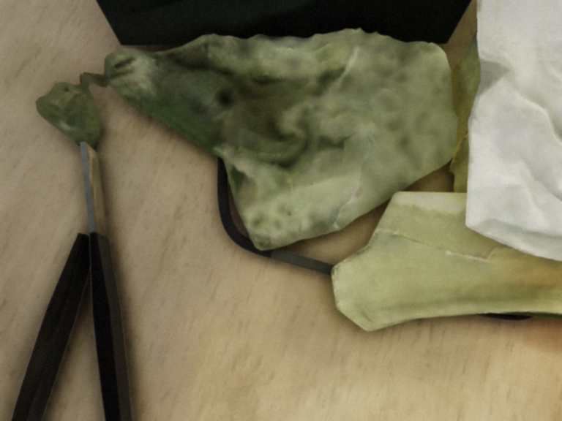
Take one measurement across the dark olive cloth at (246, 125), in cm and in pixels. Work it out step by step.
Actual size ≈ 12.0 cm
Edges: (243, 38), (251, 240)
Size in pixels = √((251 - 243)² + (240 - 38)²) = 202 px
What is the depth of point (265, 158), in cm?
24.3
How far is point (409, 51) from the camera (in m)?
0.233
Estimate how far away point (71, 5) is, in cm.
28.9
